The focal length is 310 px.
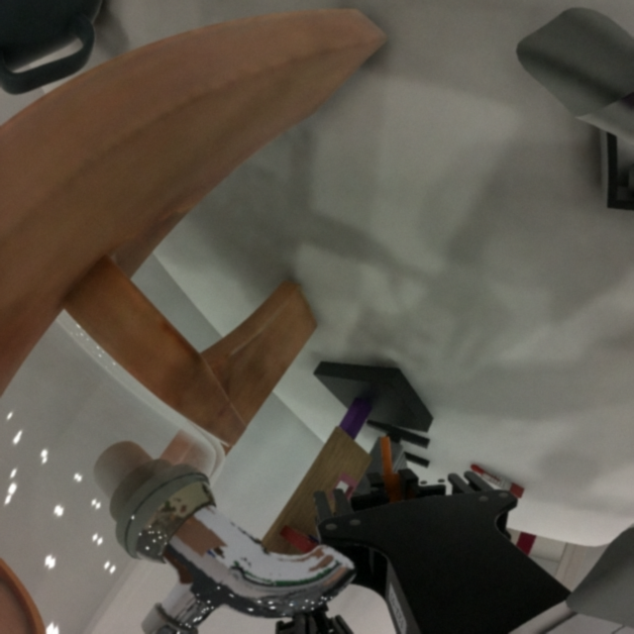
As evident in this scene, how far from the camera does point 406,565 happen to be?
0.247 feet

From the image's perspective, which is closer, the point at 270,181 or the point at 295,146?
the point at 295,146

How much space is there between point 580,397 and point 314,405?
321 mm

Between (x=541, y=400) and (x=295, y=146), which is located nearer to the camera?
(x=295, y=146)

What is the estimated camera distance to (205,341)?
15.24 inches

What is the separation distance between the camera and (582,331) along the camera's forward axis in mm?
98

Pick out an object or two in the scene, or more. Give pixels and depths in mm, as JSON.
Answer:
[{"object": "wooden dispenser stand", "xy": [84, 233], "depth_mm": 33}]

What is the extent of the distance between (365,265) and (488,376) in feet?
0.316

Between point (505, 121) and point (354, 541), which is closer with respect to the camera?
point (505, 121)

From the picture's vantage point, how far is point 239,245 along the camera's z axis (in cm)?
19.8

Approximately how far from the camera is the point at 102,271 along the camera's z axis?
4.5 centimetres

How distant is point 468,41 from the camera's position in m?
0.054

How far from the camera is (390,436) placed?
0.293 metres

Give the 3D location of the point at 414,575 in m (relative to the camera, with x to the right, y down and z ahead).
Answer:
(0.030, 0.079, 0.069)

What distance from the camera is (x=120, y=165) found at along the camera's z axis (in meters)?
0.029

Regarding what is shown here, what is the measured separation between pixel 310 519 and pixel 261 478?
33.4 cm

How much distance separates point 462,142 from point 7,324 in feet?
0.378

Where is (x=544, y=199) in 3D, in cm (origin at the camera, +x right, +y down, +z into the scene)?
(7.3, -3.8, 7.6)
